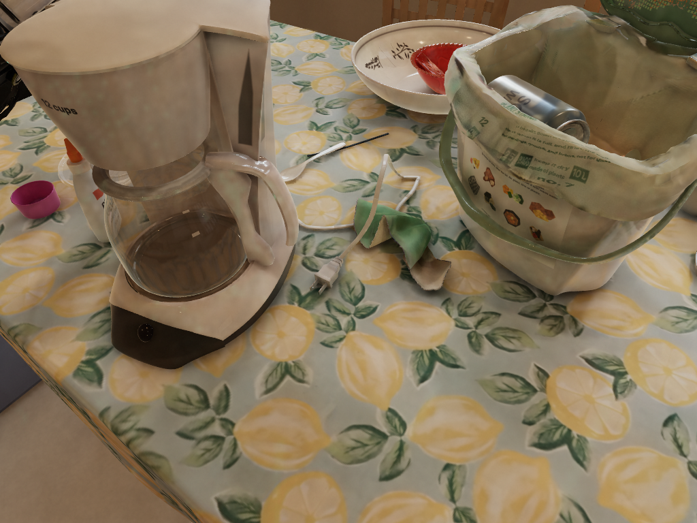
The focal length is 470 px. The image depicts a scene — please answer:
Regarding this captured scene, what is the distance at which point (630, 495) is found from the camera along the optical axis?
40.8 centimetres

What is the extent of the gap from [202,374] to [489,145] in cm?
37.7

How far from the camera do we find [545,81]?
22.57 inches

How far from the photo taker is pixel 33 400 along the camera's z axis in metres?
1.319

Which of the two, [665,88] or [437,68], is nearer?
[665,88]

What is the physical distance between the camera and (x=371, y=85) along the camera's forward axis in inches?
31.84

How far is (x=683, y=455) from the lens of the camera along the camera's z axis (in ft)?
1.411

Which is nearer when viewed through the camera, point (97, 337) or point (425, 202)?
point (97, 337)

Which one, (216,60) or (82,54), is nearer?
(82,54)

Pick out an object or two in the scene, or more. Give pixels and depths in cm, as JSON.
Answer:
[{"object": "magenta round container", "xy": [48, 201], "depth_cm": 67.8}, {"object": "spoon", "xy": [291, 171], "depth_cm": 74.7}, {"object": "green cloth", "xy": [386, 217], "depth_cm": 60.7}, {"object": "coffee maker", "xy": [161, 248], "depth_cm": 44.9}, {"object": "pale green container", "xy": [652, 110], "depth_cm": 50.1}]

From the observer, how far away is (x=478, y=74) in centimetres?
50.9

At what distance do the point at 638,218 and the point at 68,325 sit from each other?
23.77 inches

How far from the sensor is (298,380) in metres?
0.493

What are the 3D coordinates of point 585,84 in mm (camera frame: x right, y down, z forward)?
(268, -200, 536)

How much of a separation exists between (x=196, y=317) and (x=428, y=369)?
0.249 meters

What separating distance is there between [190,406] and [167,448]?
4.3 cm

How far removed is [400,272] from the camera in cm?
59.4

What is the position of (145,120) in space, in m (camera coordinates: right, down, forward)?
(-0.155, -0.107, 0.360)
